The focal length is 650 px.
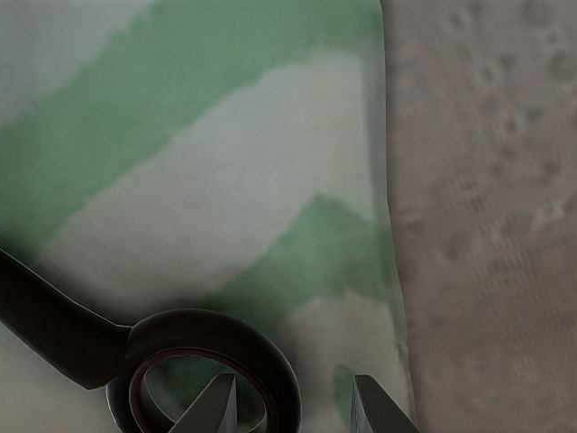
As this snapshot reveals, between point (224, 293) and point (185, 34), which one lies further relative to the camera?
point (224, 293)

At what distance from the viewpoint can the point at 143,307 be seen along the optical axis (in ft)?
0.382

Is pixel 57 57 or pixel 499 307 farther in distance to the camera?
pixel 499 307

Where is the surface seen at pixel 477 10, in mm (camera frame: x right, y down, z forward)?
(27, -30, 95)

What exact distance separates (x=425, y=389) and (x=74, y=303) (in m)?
0.068

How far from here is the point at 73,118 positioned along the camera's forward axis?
0.101m

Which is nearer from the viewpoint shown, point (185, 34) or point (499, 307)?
point (185, 34)

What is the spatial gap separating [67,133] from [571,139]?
0.080 m

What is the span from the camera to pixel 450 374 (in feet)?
0.412

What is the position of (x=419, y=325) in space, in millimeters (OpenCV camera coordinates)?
(24, 20, 120)

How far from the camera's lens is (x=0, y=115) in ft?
0.329

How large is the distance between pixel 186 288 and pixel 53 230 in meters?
0.025

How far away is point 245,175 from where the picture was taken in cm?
10.5

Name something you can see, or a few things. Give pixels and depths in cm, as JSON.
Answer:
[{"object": "black handled scissors", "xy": [147, 343], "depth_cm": 10.7}]

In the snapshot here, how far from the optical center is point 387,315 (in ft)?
0.386

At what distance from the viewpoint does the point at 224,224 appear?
4.30 inches

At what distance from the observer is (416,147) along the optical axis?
10.5 centimetres

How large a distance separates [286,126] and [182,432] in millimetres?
47
